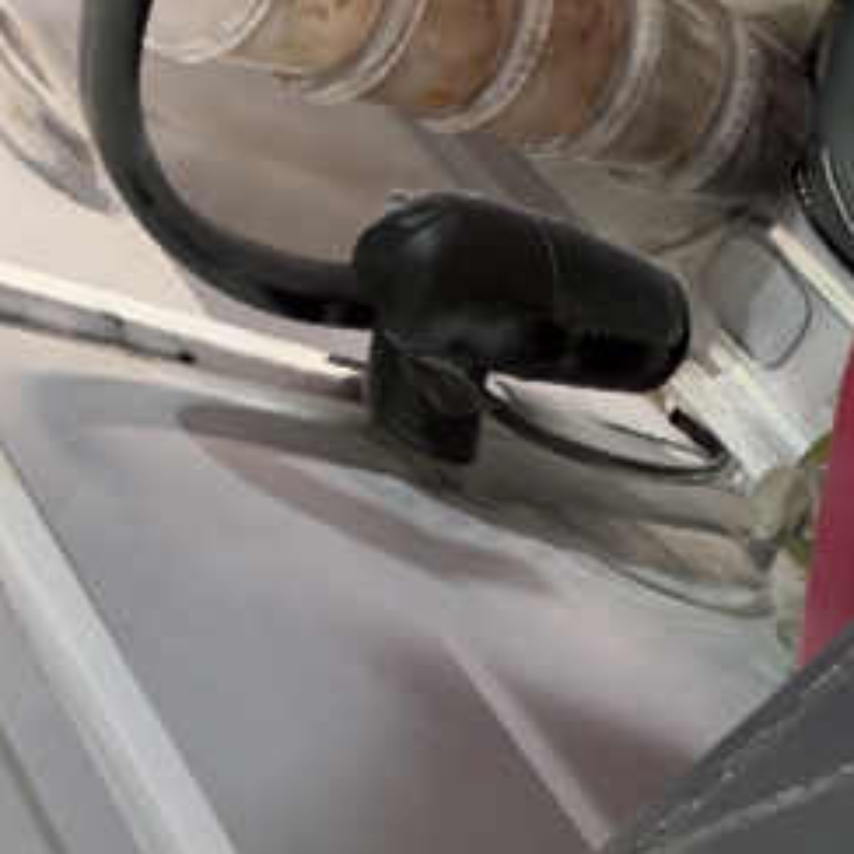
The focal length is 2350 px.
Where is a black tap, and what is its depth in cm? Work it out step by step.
Location: (481, 274)
Edge pixels: (367, 359), (636, 252)
Span in the image = sqrt((636 - 367)^2 + (359 - 252)^2) = 289 px
Physical span ≈ 13.4 cm
Distance from the camera = focal length * physical span / span in the image = 2350 * 13.4 / 289 = 109.0 cm
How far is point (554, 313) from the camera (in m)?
1.022
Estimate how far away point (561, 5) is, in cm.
116.7
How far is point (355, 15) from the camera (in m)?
1.103
